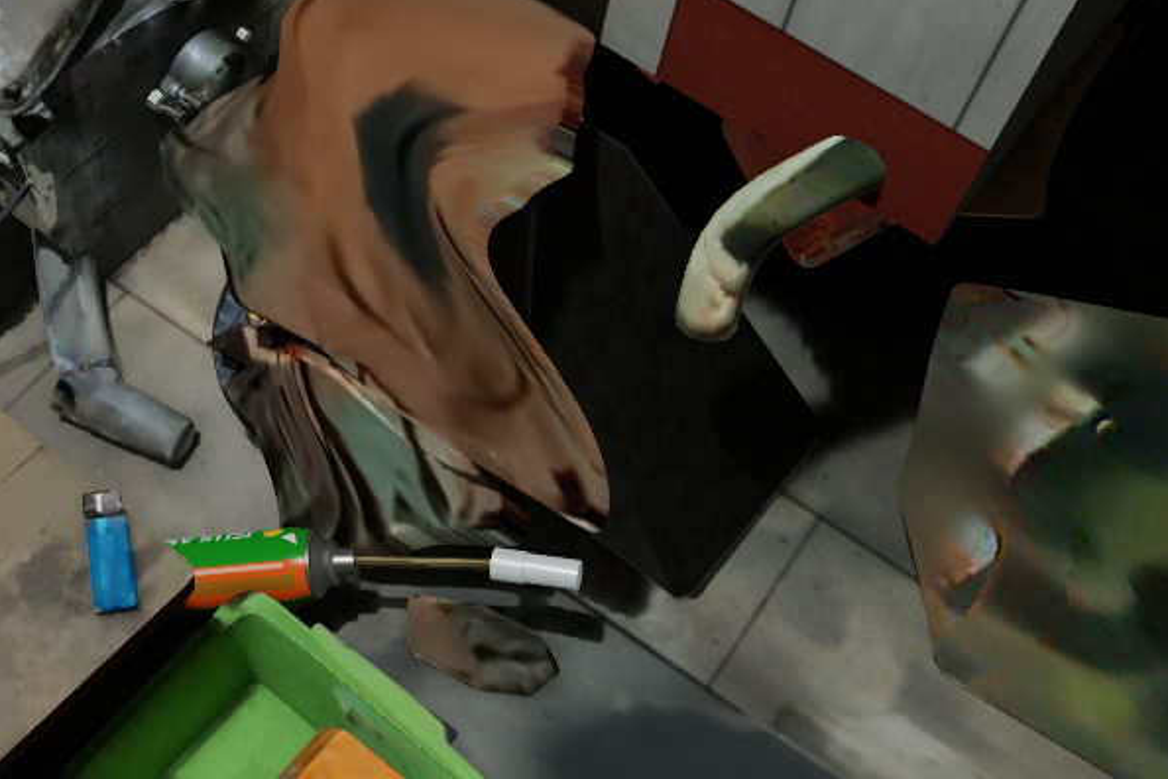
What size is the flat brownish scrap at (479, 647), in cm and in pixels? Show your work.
Real size ≈ 11.4 cm
Edges: (407, 614), (550, 680)
Size in pixels = √((550 - 407)² + (680 - 614)²) = 157 px
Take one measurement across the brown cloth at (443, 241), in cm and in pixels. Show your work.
Real size ≈ 26.3 cm
Edges: (353, 375), (587, 29)
Size in pixels = √((587 - 353)² + (375 - 29)²) = 418 px
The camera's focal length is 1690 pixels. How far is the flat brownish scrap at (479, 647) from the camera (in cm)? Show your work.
Depth = focal length · real size / size in pixels = 1690 · 11.4 / 157 = 122.7 cm
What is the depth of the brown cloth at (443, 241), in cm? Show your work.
Depth = focal length · real size / size in pixels = 1690 · 26.3 / 418 = 106.3 cm
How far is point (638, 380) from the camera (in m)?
1.144
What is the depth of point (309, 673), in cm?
113.2
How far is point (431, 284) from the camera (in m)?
1.030
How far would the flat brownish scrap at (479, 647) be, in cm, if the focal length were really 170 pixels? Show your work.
Depth = focal length · real size / size in pixels = 170 · 11.4 / 157 = 12.3 cm
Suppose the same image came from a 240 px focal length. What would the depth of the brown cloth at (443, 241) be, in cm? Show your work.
Depth = focal length · real size / size in pixels = 240 · 26.3 / 418 = 15.1 cm
